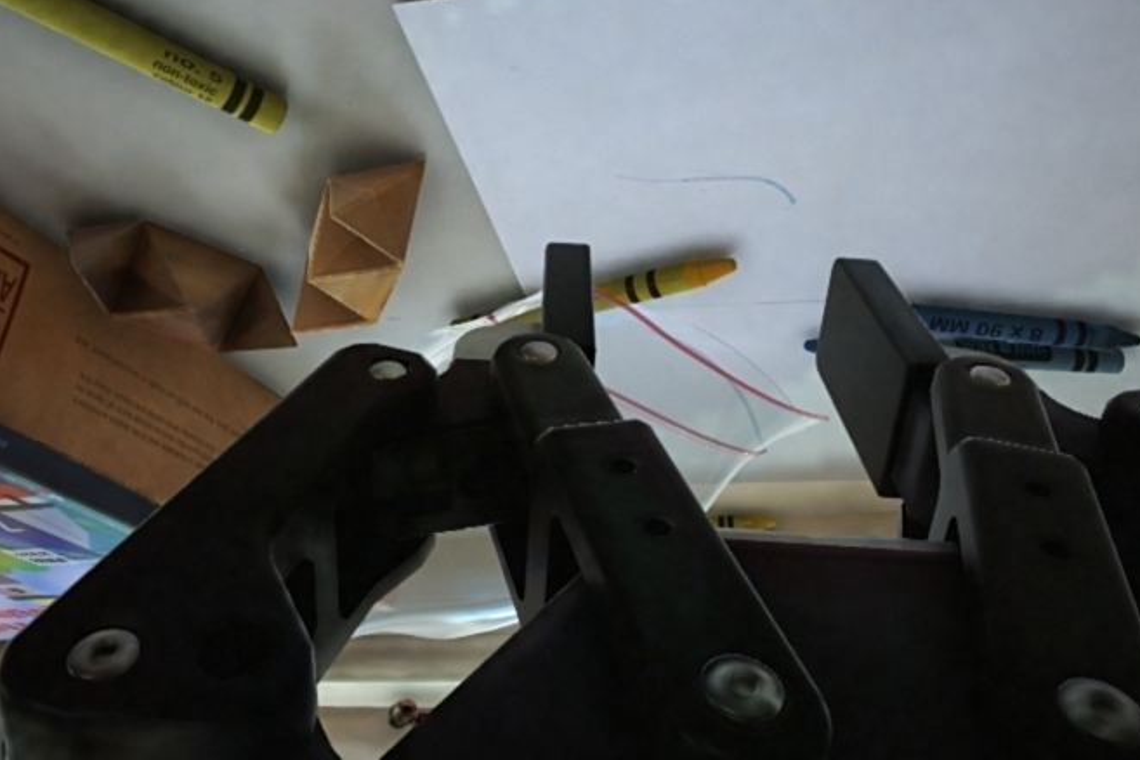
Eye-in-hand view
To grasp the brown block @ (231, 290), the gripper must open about 2.9 centimeters.
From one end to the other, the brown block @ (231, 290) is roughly 6.0 centimeters.
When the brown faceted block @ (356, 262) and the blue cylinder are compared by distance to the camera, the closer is the brown faceted block.
